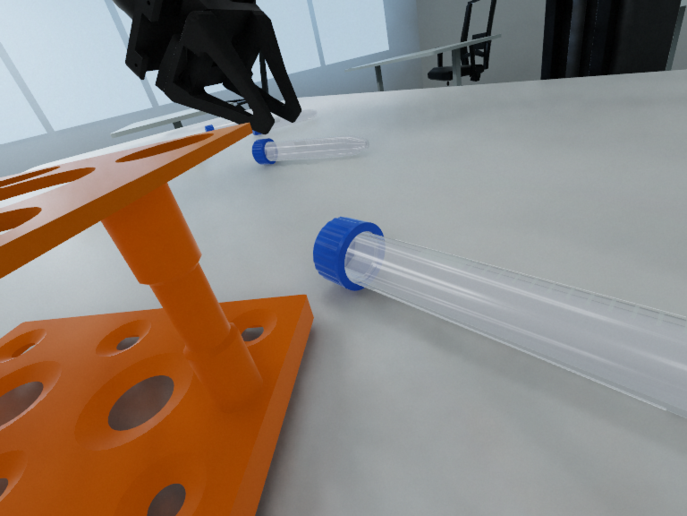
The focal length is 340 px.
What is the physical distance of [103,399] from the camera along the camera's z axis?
0.07m

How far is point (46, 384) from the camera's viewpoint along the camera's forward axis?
85 mm

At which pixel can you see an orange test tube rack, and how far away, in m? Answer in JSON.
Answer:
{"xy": [118, 476], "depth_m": 0.057}

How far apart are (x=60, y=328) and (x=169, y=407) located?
0.210 ft

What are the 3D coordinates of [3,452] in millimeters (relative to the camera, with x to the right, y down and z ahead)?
(-68, 39, 67)

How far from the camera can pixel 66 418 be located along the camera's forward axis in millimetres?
71

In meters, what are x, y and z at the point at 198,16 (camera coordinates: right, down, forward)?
(-0.092, -0.152, 0.213)

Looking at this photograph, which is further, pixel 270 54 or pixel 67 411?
pixel 270 54

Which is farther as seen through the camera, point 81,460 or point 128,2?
point 128,2

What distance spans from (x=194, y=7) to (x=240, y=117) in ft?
0.23

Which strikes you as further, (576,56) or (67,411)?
(576,56)

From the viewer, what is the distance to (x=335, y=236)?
3.85 inches

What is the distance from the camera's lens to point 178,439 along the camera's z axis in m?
0.06

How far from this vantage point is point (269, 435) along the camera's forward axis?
62 mm

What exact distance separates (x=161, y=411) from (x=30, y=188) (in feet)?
0.17

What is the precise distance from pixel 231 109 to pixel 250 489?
10.14 inches

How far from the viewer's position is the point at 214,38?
220 millimetres

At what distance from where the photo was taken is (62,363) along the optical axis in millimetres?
89
